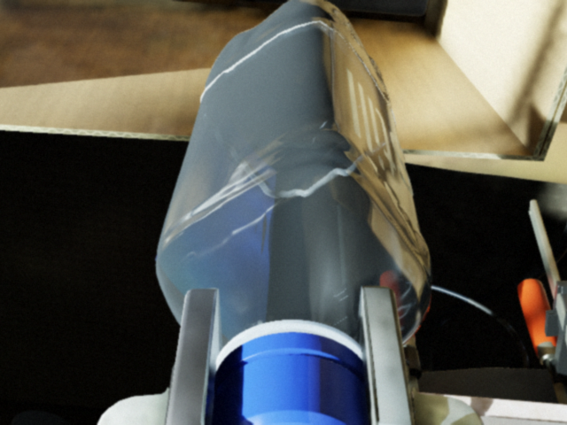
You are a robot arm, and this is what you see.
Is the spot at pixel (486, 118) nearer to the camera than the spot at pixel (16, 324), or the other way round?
the spot at pixel (486, 118)
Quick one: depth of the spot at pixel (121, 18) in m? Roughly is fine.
0.5 meters
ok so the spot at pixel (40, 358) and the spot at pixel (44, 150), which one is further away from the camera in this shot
the spot at pixel (40, 358)
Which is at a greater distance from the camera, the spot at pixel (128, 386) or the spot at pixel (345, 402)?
the spot at pixel (128, 386)
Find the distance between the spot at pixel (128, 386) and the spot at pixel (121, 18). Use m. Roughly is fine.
1.4 meters
